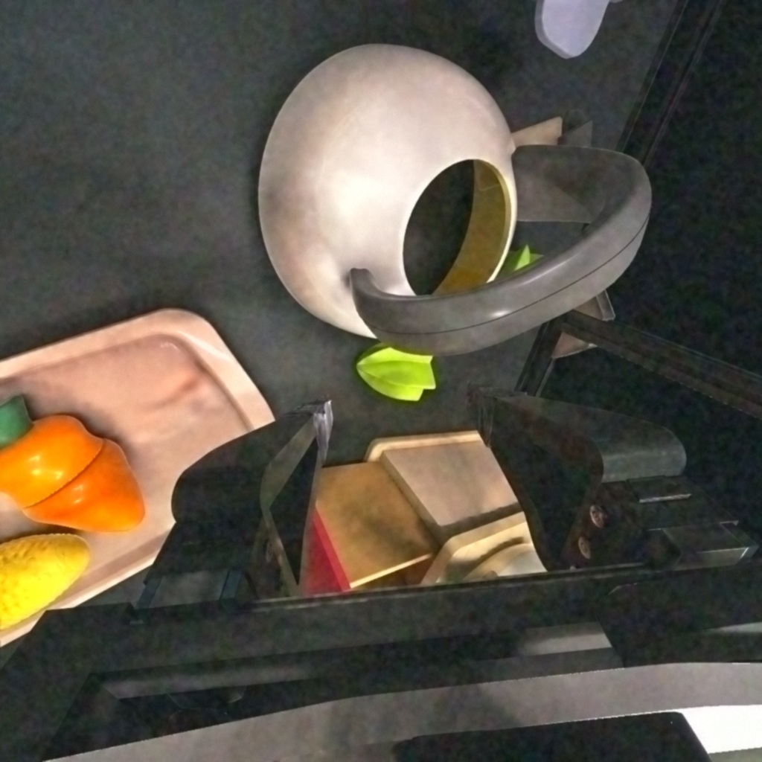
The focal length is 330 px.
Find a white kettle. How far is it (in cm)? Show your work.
Pixel: (363, 195)
Endpoints: (261, 142), (616, 279)
Span in the image = √((616 − 261)² + (279 − 142)²) = 381 px
Real span ≈ 13.3 cm
Distance from the camera = focal length × real span ÷ span in the image = 330 × 13.3 ÷ 381 = 11.5 cm
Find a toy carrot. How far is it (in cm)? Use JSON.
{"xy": [22, 440], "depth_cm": 12.5}
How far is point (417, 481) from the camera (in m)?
0.253
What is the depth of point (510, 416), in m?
0.112
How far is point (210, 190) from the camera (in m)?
0.137
